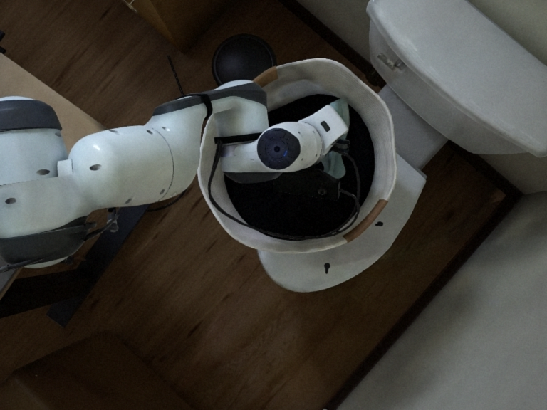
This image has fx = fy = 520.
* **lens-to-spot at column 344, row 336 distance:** 1.82 metres
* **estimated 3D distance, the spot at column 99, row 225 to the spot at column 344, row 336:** 0.96 metres
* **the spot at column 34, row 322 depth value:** 1.85 metres
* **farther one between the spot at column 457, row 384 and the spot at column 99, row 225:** the spot at column 99, row 225
